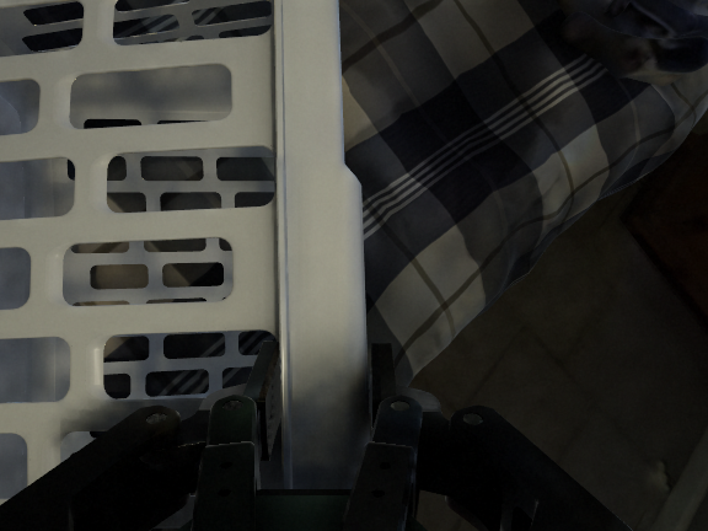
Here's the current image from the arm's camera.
At what distance from the camera does the spot at x=597, y=55 appear?
1: 16.5 inches 2: 67.6 inches 3: 8.2 inches 4: 33.4 inches

4

When you look at this photo, can you tell me which of the two, the spot at x=30, y=188 or the spot at x=686, y=208, is positioned farther away from the camera that took it?
1: the spot at x=686, y=208 2: the spot at x=30, y=188

1

what is distance of the spot at x=491, y=257 to the camera
1: 69.0 inches 2: 31.9 inches

2

